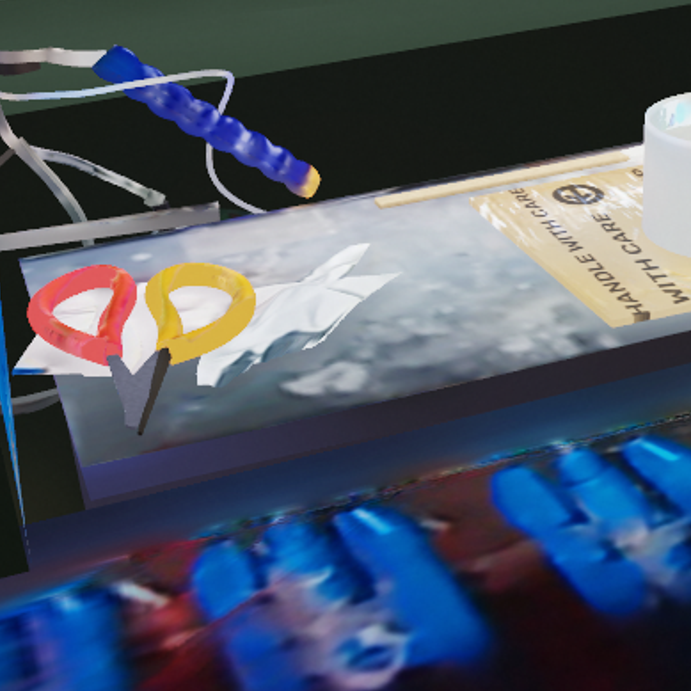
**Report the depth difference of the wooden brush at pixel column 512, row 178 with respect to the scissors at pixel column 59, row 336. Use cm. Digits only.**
16.1

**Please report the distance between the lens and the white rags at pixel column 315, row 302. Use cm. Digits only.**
63.0

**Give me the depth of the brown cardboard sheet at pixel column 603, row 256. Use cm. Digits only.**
67.7

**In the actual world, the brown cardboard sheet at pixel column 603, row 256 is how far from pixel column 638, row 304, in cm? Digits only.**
5.7

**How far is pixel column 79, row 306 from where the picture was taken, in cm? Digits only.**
67.1

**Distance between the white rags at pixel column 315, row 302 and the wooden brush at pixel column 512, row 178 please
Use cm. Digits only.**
20.5

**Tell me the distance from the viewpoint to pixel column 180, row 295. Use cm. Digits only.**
67.4

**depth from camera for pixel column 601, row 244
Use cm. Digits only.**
69.1

